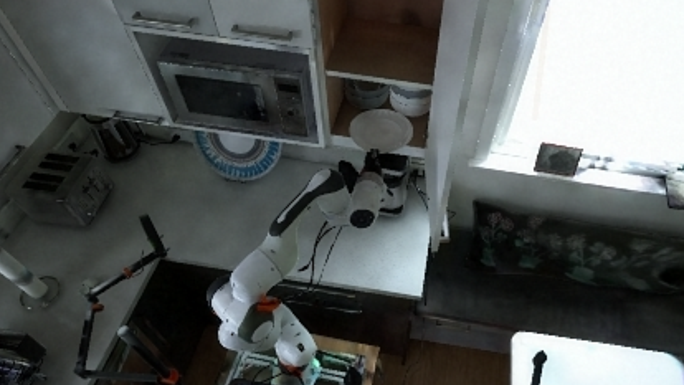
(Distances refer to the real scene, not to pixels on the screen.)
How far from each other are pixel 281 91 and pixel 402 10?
1.656 ft

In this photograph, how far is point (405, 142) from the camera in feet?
5.407

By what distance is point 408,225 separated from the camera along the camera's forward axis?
213.7 centimetres

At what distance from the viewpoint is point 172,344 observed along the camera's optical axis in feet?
7.880

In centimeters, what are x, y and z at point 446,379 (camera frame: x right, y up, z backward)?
(59.2, -103.5, -258.2)

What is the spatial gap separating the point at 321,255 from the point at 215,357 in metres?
1.126

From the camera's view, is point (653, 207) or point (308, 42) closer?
point (308, 42)

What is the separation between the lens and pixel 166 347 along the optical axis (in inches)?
92.30

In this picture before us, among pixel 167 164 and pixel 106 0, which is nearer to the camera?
pixel 106 0

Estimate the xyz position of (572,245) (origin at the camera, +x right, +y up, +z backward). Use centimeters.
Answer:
(113.7, -25.8, -221.2)

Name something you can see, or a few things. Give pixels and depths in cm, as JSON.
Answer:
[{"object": "floral cushion", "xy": [658, 266], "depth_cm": 212.1}, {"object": "white paper plate", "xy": [389, 124], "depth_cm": 173.0}]

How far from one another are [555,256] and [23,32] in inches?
89.69

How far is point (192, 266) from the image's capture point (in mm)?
2190

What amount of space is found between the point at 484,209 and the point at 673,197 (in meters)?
0.838

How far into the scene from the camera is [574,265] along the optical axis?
2221 millimetres

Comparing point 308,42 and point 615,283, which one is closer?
point 308,42

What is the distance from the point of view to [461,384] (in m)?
2.559

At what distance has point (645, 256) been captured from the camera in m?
2.135
